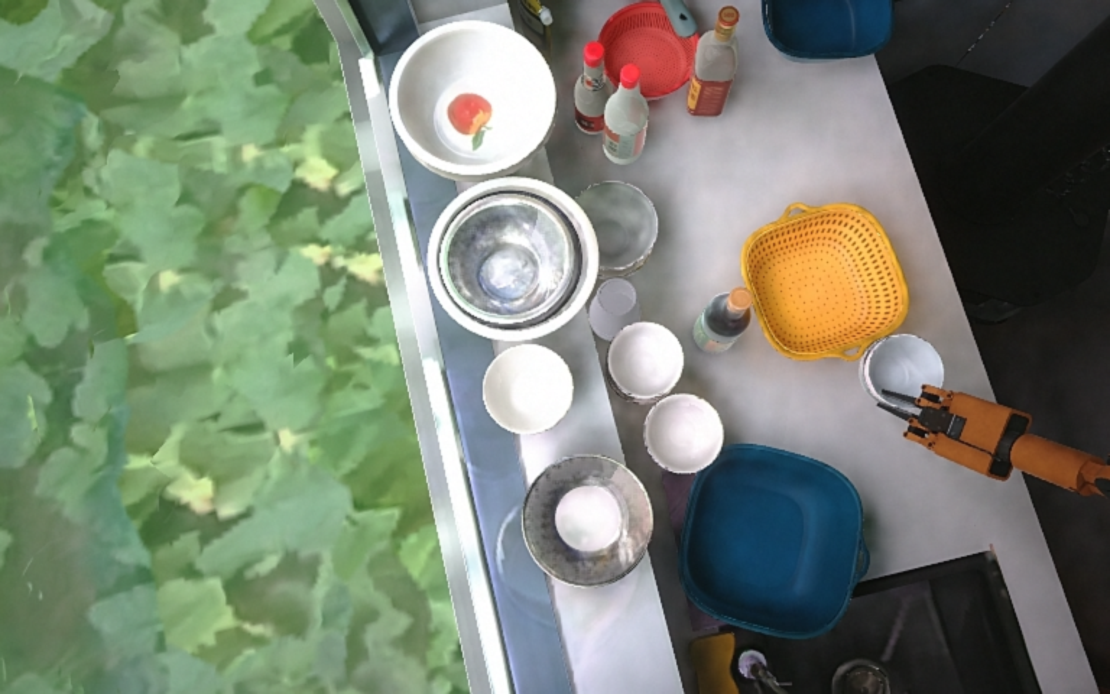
Question: width of the steel bowl at <609, 473>?
1. 16.8 cm
2. 34.3 cm
Answer: 1. 16.8 cm

Question: Width of the large dark teal basin at <768, 579> greater than 14 cm?
1. Yes
2. No
Answer: 1. Yes

Question: The small steel bowl at <502, 263> and the yellow colander basket at <836, 262>: which is further from the camera?
1. the small steel bowl
2. the yellow colander basket
Answer: 2. the yellow colander basket

Question: How much is the width of the white basin at <469, 91>?
1. 22.7 cm
2. 13.5 cm
Answer: 1. 22.7 cm

